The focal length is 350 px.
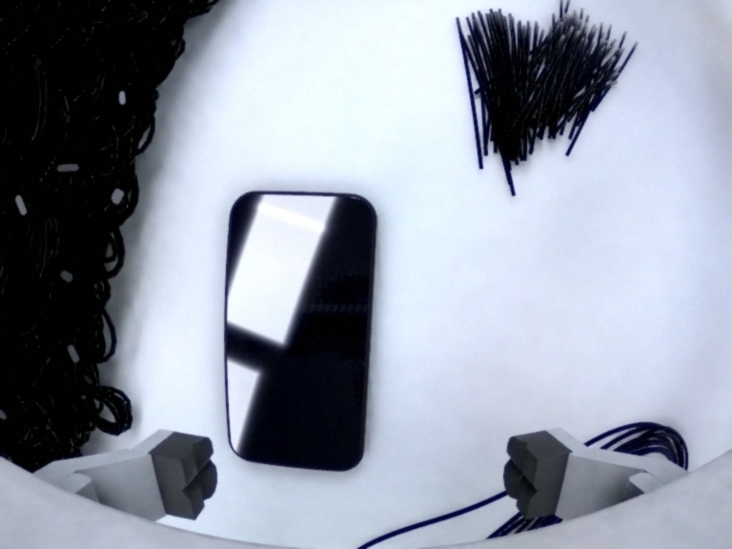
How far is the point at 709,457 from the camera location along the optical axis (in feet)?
0.577

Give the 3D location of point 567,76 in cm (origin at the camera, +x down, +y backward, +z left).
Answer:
(-12.1, -16.7, -12.3)

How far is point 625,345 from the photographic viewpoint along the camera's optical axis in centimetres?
17.3

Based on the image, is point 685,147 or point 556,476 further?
point 685,147

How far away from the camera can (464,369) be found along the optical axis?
17.1 cm

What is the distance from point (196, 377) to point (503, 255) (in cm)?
17.5

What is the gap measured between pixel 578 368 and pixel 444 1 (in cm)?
23.6

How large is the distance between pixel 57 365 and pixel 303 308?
142mm

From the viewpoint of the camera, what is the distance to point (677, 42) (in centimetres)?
17.3

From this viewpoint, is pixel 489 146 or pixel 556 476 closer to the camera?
pixel 556 476

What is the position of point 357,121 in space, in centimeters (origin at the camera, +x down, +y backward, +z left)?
(-7.9, -16.9, 0.4)

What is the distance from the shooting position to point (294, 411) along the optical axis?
0.159 meters

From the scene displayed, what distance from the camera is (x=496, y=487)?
0.565 feet

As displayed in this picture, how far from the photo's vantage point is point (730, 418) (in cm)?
17.6

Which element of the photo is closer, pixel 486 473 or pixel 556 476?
pixel 556 476

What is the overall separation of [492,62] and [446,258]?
0.119 meters

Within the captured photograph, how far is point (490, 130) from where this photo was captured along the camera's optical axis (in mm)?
170
